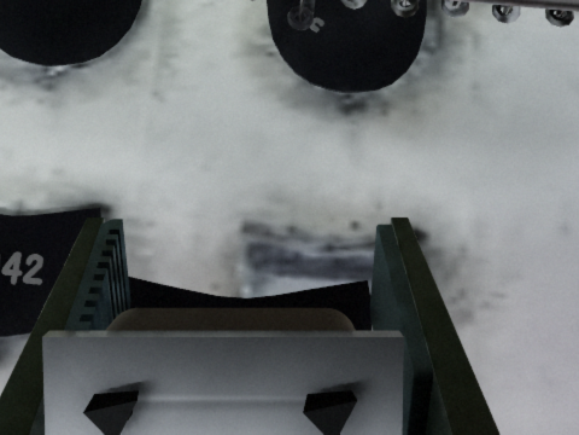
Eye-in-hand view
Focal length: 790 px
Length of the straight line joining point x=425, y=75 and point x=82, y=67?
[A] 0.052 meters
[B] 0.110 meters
[B] 0.110 meters
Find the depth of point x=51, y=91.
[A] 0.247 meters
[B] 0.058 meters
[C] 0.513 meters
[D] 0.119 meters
[A] 0.247 meters
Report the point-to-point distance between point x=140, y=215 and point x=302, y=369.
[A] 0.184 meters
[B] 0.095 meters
[A] 0.184 meters
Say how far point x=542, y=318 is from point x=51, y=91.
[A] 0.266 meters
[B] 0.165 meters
[B] 0.165 meters
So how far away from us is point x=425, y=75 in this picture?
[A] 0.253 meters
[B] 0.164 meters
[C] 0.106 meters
[A] 0.253 meters
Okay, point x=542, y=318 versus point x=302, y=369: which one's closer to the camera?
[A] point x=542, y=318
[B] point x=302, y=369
[B] point x=302, y=369
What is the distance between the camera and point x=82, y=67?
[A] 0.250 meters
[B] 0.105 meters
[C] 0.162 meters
[A] 0.250 meters
